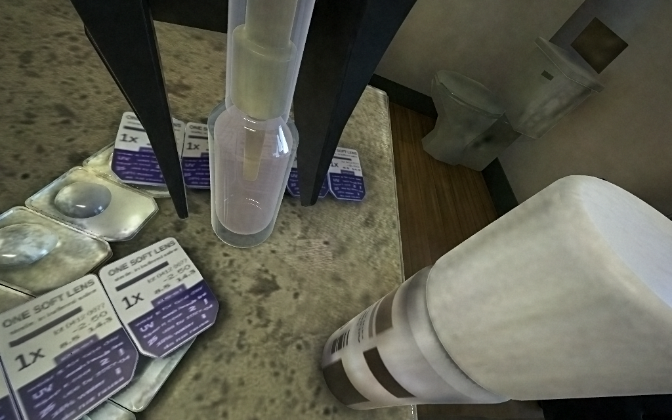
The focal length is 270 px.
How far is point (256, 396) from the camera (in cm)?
11.0
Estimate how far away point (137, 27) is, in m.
0.061
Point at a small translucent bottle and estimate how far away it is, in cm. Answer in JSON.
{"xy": [239, 149], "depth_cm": 8.9}
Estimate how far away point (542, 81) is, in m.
1.525
